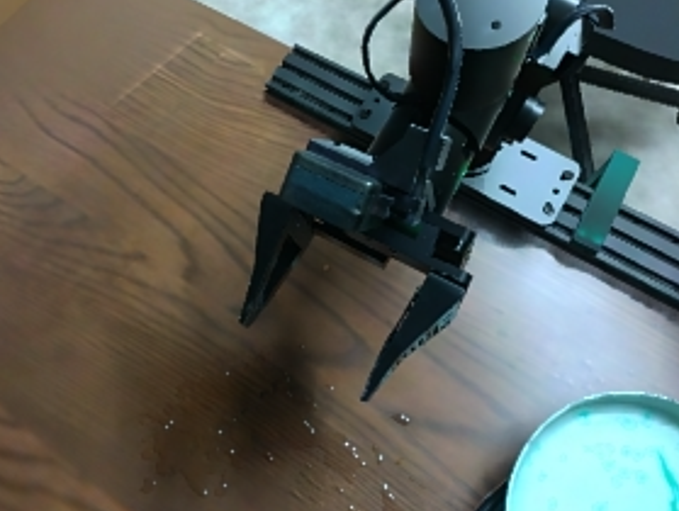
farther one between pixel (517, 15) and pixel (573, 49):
Pixel (573, 49)
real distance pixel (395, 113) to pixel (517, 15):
95 millimetres
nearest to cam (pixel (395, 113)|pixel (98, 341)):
Pixel (395, 113)
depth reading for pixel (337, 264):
527 millimetres
